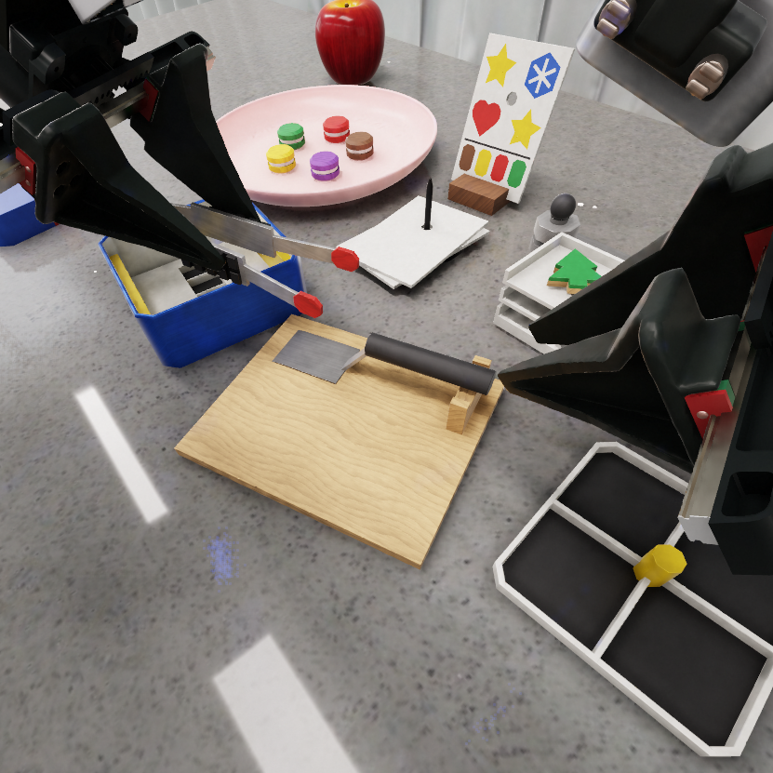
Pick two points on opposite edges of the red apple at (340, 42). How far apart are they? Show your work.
True size ≈ 8.3 cm
Endpoints: (316, 42), (384, 42)
Size in the image = 384 - 316 = 68 px
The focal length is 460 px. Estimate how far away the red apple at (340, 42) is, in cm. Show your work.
Distance = focal length × true size / size in the image = 460 × 8.3 / 68 = 56.1 cm
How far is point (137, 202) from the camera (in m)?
0.21
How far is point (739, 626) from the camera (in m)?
0.20
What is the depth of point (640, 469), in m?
0.25
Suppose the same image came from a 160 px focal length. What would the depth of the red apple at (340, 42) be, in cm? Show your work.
Distance = focal length × true size / size in the image = 160 × 8.3 / 68 = 19.5 cm
